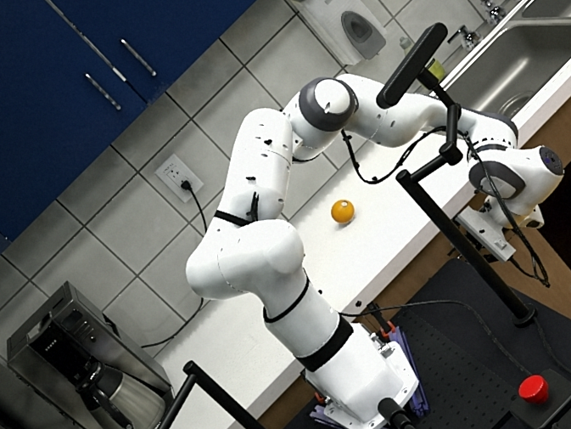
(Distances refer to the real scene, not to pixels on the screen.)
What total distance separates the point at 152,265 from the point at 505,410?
1307mm

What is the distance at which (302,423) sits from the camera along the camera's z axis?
6.239ft

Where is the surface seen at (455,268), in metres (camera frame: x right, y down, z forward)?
(0.343, 0.110, 1.924)

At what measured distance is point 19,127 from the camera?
2.05 metres

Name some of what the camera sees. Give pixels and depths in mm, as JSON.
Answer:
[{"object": "dispenser", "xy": [354, 27], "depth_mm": 2509}, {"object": "socket", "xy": [175, 169], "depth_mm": 2538}, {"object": "steel coffee carafe", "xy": [120, 404], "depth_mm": 2228}]

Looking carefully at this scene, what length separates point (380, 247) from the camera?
7.106ft

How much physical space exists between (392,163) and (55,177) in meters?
0.88

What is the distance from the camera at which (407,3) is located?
8.739ft

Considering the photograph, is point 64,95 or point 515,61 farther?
point 515,61

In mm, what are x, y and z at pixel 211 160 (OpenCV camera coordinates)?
(-201, -146, 2572)

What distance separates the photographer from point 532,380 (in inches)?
55.10

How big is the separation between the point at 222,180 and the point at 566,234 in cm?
98.9

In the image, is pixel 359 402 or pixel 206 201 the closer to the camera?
pixel 359 402

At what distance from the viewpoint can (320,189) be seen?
2682 mm

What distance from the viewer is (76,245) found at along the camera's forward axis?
250.2 centimetres

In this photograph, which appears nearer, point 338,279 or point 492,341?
point 492,341

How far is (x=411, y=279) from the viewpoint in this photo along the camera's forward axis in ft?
7.06

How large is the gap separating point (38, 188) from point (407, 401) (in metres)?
0.95
